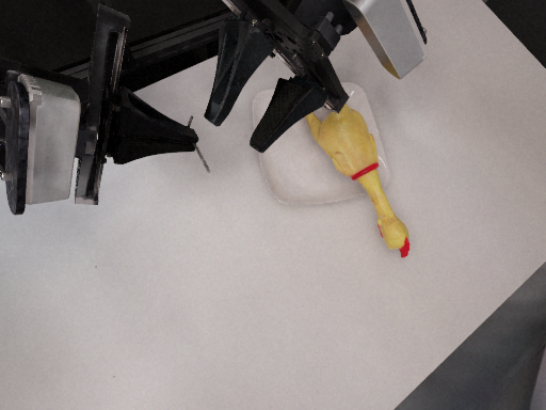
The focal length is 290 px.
When you look at this photo, can you tell me which of the two, the spot at pixel (398, 84) or the yellow rubber chicken located at (354, 160), is positioned farther away from the camera that took it? The spot at pixel (398, 84)
Check: the spot at pixel (205, 4) nearer than 900 millimetres to camera? (yes/no) Yes
For this image, is the spot at pixel (453, 196) less than 1000 millimetres away from the camera? (yes/no) Yes
What's the distance to the spot at pixel (32, 242) from the camera position? 456 millimetres
In this picture, how far from the camera is the spot at pixel (196, 188)? 512 millimetres
Checking: how far is the spot at pixel (453, 196) from the yellow rubber chicken located at (354, 160)? 237 millimetres
The spot at pixel (388, 194) is how far from the camera? 556 millimetres
I need the actual distance from the spot at pixel (398, 84) to the spot at pixel (388, 194), not the on-screen one. 251 millimetres
